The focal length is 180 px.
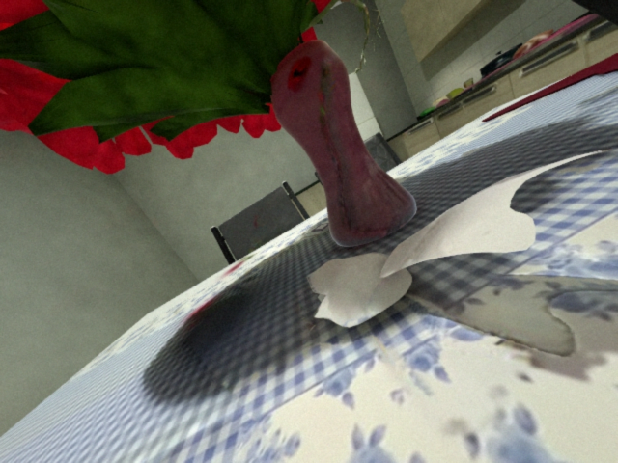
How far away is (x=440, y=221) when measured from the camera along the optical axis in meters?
0.098

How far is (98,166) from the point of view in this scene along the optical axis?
0.829ft

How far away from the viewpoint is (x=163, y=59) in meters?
0.171

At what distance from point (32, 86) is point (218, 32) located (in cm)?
18.7

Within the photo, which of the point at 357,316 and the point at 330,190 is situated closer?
the point at 357,316

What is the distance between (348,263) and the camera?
0.518 feet

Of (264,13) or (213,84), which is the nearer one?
(264,13)

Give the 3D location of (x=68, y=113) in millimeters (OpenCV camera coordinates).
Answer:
(-240, -118, 180)

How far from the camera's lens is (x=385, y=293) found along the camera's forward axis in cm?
12.3

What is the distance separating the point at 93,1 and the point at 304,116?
17.1 cm

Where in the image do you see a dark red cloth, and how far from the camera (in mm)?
(601,68), 366 mm

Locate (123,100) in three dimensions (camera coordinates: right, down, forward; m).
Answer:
(-0.195, -0.138, 0.190)

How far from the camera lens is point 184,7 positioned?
0.487 ft

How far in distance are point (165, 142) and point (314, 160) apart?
25.2 cm

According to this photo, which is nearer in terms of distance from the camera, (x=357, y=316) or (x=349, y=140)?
(x=357, y=316)

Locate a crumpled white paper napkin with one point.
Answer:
[346, 279]

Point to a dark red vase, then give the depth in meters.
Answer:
[301,84], 0.200 meters

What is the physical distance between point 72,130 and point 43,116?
4.8 centimetres

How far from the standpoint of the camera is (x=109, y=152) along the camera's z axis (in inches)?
10.68

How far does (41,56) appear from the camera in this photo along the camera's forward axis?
140mm
